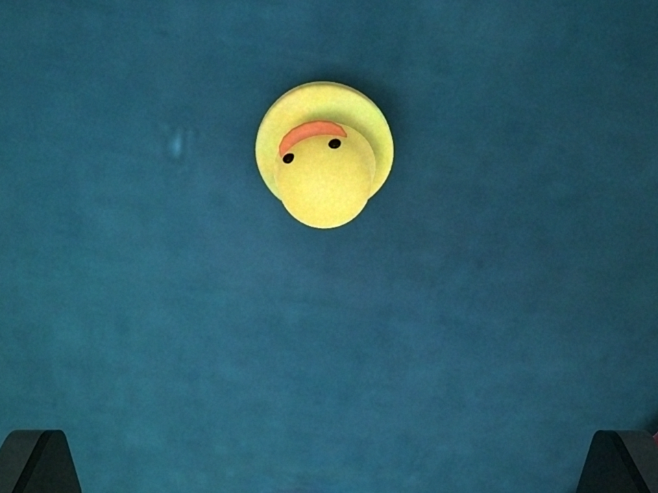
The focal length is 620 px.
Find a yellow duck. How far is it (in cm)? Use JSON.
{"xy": [308, 155], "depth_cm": 19.1}
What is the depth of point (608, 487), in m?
0.096
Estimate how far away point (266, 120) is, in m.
0.215
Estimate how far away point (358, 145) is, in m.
0.201
